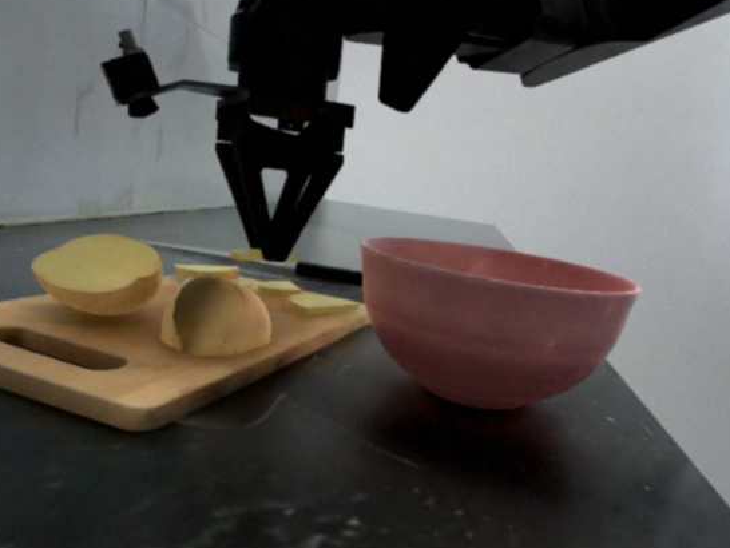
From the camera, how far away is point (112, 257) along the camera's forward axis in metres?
0.346

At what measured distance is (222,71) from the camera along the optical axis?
1.112 meters

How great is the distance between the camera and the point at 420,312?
279 mm

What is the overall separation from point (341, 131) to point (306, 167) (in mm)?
31

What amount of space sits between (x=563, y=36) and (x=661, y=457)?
36.3cm

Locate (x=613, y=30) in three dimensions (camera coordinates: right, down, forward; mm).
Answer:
(221, -218, 538)

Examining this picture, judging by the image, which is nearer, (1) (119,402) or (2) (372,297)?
(1) (119,402)

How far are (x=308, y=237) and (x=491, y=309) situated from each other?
70.1 cm

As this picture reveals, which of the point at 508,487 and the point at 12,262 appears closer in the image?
the point at 508,487

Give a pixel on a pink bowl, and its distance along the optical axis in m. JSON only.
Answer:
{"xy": [538, 342], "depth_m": 0.268}

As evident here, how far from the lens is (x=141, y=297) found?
337mm

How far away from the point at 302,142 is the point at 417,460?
20.6 centimetres

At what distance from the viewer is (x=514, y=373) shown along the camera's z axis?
0.276m

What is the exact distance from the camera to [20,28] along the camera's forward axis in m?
0.619

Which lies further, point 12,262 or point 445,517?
point 12,262

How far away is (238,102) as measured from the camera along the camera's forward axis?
36.2cm

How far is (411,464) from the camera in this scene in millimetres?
240

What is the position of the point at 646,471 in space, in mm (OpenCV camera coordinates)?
(124, 87, 264)
